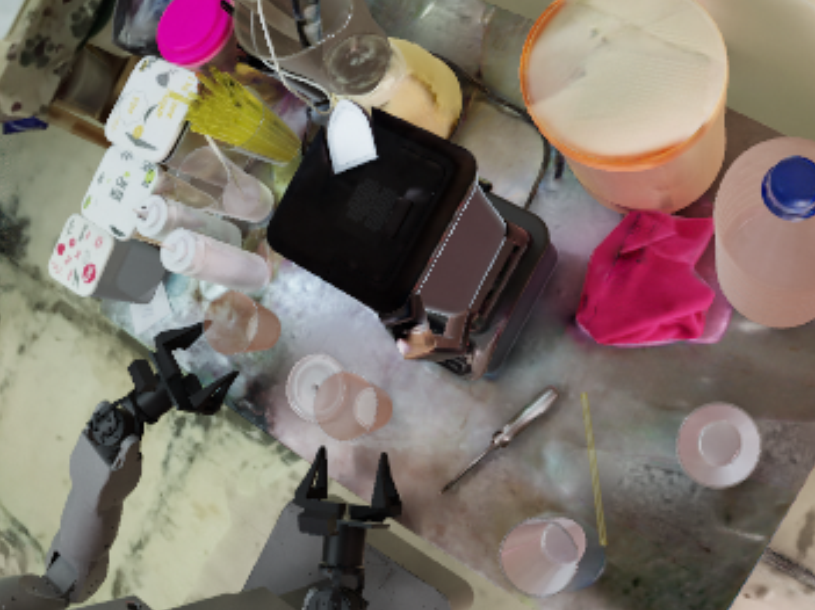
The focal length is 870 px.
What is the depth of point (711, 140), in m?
0.94
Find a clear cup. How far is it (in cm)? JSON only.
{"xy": [242, 200], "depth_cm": 118.2}
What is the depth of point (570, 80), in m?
0.90
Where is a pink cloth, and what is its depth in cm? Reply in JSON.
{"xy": [644, 256], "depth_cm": 108.1}
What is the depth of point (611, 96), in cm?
88.9
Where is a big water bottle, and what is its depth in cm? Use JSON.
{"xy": [797, 279], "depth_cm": 84.0}
